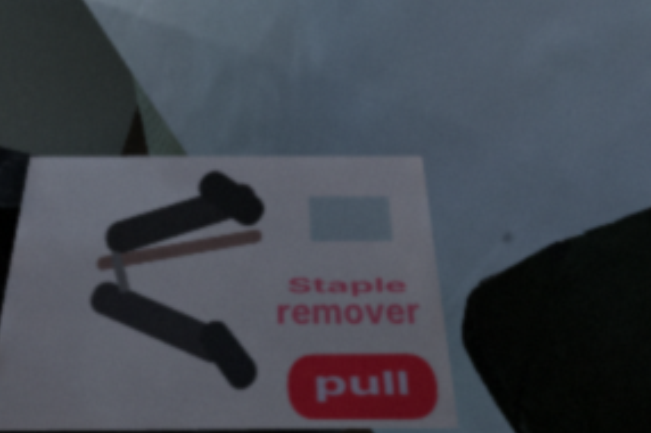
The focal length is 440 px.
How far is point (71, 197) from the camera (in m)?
0.062
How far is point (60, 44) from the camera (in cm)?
175.0
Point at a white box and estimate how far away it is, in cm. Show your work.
Location: (333, 304)
Edge pixels: (5, 293), (438, 293)
Apparent span = 438 - 5 = 433 px
Real span ≈ 5.8 cm
Distance from the camera = focal length × real span / apparent span = 440 × 5.8 / 433 = 5.9 cm
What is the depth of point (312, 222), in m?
0.061
